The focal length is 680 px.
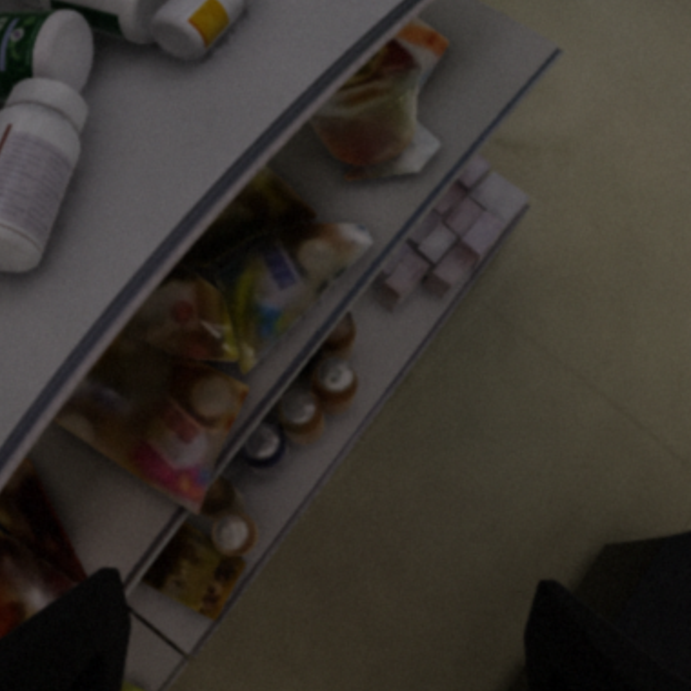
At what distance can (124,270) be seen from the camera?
291 millimetres

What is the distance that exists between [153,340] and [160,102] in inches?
12.33

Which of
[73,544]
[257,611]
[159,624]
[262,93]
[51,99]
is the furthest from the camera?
[257,611]

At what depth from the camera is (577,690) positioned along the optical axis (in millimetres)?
81

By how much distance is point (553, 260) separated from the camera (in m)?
1.17

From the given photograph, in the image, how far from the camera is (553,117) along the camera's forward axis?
1276 millimetres

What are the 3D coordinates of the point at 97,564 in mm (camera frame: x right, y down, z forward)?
(-230, 196, 571)

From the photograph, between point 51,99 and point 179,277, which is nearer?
point 51,99

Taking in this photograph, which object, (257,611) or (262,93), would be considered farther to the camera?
(257,611)

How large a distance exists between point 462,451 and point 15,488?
2.266ft

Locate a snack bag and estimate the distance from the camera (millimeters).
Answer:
[148,390], 590 millimeters

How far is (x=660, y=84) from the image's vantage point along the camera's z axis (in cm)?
132.8

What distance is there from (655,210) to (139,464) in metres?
1.08

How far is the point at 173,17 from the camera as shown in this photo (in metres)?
0.30

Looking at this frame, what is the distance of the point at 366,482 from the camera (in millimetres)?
1033

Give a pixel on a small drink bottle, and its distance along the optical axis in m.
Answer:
(340, 386), 0.862 m

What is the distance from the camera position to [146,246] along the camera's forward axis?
29.4 cm

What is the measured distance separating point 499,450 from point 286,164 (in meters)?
0.58

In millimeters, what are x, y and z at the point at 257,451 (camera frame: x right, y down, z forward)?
(-110, 132, 831)
